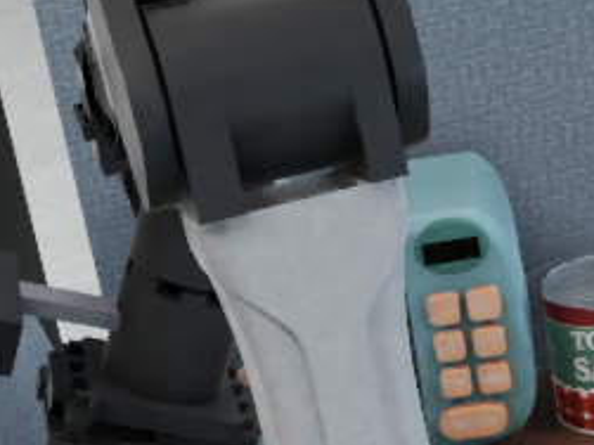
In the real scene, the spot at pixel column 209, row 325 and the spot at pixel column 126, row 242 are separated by 13.0 inches, point to point.
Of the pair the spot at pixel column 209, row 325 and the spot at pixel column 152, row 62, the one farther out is the spot at pixel column 209, row 325.
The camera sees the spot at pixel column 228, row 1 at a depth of 23.8 inches.
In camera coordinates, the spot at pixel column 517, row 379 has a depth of 42.7 inches.
